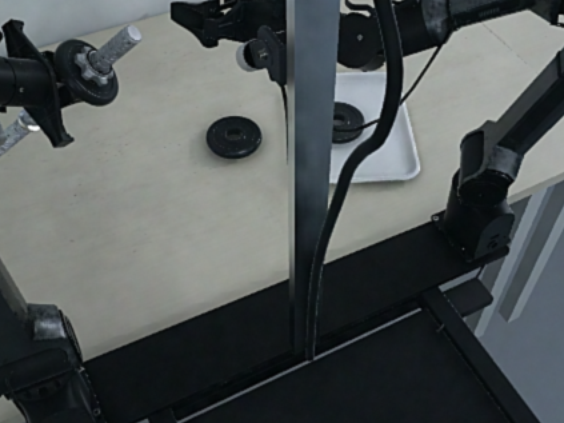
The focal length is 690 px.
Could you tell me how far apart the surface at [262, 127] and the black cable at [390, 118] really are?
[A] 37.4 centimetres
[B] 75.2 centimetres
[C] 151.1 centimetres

B

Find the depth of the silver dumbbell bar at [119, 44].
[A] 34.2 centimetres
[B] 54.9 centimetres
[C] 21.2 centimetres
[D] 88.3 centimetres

D

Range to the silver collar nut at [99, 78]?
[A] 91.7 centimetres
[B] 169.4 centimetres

A

